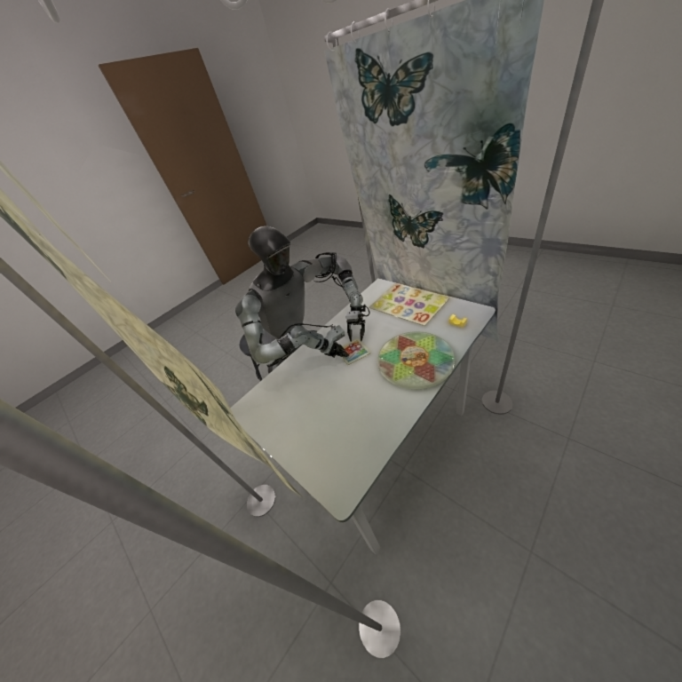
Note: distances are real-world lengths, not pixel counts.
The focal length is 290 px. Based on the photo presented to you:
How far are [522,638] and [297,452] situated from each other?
1.07 m

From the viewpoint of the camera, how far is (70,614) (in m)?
1.39

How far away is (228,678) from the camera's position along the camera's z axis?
3.678 ft

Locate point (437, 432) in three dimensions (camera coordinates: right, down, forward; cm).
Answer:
(54.8, 52.3, 165.3)

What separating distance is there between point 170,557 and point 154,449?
0.75 m

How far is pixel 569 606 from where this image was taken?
1.07m

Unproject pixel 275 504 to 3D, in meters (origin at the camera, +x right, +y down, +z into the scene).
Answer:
(-0.349, 0.877, 1.556)

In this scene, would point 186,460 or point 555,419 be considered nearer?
point 555,419

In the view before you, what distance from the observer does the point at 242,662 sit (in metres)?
1.15

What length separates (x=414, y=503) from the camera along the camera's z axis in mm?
1419

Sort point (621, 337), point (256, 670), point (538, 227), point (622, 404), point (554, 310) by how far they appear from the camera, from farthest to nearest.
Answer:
1. point (554, 310)
2. point (621, 337)
3. point (622, 404)
4. point (256, 670)
5. point (538, 227)

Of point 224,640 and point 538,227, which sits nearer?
point 538,227

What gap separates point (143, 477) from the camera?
185.3cm

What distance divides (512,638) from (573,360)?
4.799 ft

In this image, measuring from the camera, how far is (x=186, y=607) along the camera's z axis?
51.64 inches

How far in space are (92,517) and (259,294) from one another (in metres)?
1.83

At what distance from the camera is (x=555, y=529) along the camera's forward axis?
1236 mm
